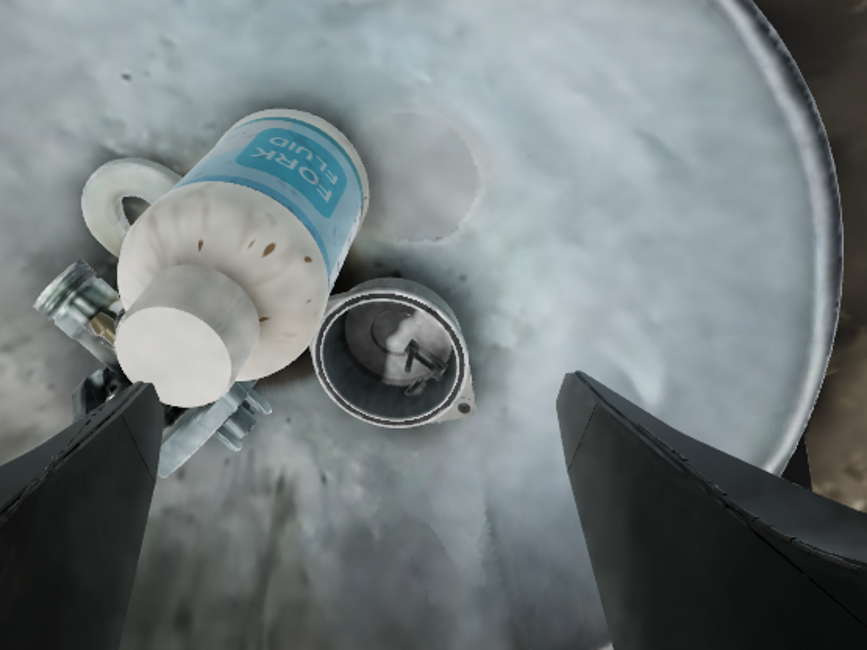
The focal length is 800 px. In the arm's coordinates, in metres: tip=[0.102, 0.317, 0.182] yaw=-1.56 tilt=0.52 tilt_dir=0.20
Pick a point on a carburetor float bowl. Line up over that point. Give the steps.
Carburetor float bowl: pixel (389, 360)
Where the gripper would land: (402, 188)
Offset right in the picture: about -0.005 m
Offset up in the picture: about -0.067 m
Picture right, in the arm's axes = (cos(yaw), sin(yaw)) = (cos(-1.56), sin(-1.56)) = (0.011, -1.000)
Picture up, in the arm's axes = (-sin(yaw), cos(yaw)) = (1.000, 0.011)
Move = offset right * picture right + offset up * picture up = -0.005 * (0.011, -1.000) + (-0.067) * (1.000, 0.011) = (-0.067, 0.004) m
New position = tip + move = (0.102, 0.317) + (-0.067, 0.004) = (0.035, 0.321) m
Length of the move = sqrt((-0.067)^2 + 0.004^2) = 0.067 m
Already lined up (within 0.02 m)? 0.067 >= 0.02, so no
